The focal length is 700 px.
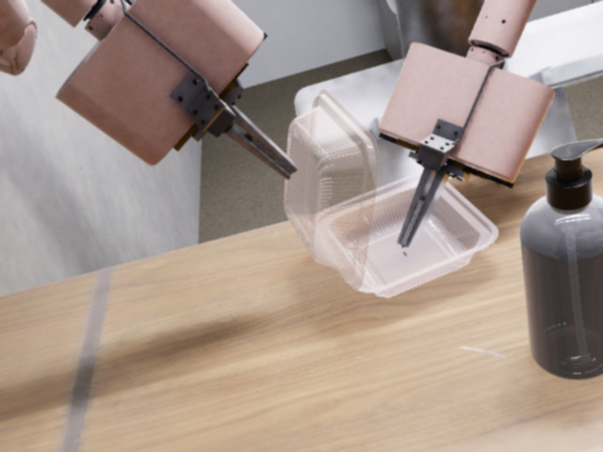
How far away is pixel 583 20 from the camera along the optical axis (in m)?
1.066

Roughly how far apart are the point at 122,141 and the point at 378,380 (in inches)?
11.66

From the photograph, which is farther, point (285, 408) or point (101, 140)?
point (101, 140)

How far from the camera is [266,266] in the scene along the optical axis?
2.545ft

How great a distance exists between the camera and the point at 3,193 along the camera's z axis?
45.13 inches

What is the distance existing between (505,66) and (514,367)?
0.598m

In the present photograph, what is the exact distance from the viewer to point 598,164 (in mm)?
777

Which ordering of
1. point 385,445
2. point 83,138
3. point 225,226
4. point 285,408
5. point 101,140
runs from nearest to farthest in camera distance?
point 385,445
point 285,408
point 83,138
point 101,140
point 225,226

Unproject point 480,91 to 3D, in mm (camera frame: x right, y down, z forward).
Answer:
(172, -129, 674)

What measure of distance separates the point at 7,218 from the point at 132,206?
686 mm

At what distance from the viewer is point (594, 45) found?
1067 mm

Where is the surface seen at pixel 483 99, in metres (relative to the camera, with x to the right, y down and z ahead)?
(0.176, -0.123, 0.678)

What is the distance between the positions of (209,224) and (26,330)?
68.74 inches

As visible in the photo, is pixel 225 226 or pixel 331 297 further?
pixel 225 226

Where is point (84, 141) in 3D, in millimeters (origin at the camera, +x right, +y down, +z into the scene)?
(-496, -193, 1600)

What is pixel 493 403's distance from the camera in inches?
21.92

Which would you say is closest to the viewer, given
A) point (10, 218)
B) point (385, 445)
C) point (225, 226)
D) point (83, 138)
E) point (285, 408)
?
point (385, 445)

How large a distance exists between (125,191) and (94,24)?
129.6cm

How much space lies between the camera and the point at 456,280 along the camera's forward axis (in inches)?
26.86

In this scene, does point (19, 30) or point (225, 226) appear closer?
point (19, 30)

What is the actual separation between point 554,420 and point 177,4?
0.427m

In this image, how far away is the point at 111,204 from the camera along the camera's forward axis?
1661 millimetres

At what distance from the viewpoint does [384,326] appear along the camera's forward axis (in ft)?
2.150
